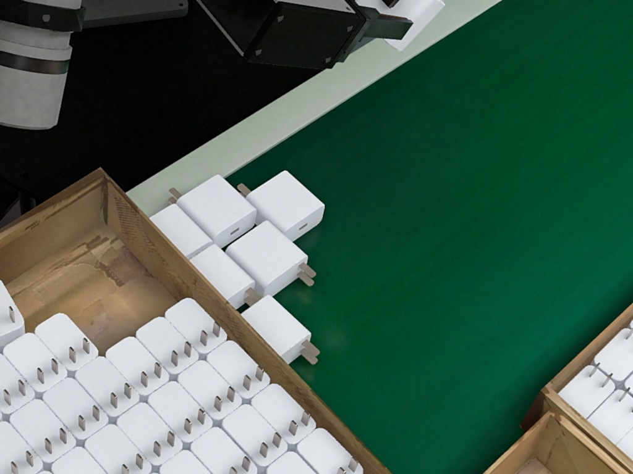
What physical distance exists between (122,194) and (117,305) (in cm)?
9.1

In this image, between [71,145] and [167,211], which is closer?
[167,211]

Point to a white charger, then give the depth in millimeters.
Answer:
[177,400], 917 millimeters

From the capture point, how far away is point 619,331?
105.1 centimetres

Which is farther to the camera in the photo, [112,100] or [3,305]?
[112,100]

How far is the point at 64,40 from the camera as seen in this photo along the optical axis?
702mm

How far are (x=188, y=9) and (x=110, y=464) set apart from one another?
1.03m

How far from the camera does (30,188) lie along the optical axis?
1.55 m

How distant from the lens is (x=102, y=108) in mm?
1650

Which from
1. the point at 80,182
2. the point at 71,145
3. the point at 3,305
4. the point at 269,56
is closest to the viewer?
the point at 269,56

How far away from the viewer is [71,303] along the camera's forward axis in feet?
3.31

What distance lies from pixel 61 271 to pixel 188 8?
0.84 metres

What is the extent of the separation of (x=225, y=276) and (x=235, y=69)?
756 mm

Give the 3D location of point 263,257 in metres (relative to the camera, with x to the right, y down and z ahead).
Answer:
(-0.044, 0.017, 1.035)

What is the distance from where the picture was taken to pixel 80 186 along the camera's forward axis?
3.281 ft

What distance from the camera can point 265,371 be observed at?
0.96 m

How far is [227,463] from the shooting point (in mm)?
893

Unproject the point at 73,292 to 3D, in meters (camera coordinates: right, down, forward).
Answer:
(-0.199, 0.046, 1.015)
